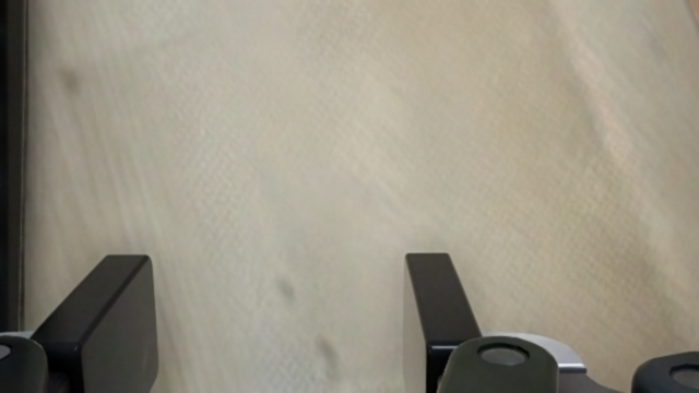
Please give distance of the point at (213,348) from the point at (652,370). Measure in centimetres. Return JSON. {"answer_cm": 9.8}
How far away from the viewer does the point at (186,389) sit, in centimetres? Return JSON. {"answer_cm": 16.2}
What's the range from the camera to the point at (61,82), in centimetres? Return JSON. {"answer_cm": 17.0}
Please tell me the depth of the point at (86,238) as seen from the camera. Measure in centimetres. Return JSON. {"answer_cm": 16.6}
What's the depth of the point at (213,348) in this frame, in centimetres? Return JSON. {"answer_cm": 16.3}
